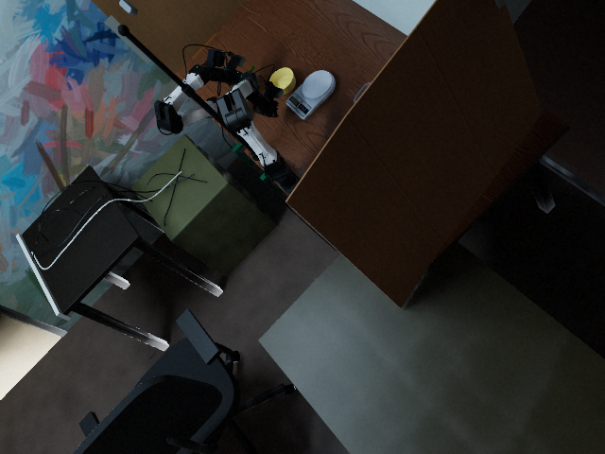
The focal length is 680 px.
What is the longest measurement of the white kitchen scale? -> 22 cm
